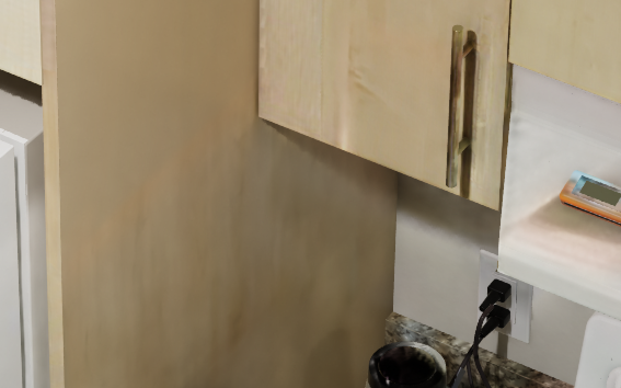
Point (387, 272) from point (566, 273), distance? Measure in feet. 2.7 feet
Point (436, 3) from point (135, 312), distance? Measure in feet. 1.6 feet
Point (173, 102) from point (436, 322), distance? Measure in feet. 2.6 feet
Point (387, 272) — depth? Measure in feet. 17.3 feet
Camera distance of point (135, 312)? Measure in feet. 15.5 feet
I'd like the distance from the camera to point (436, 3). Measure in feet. 15.0 feet
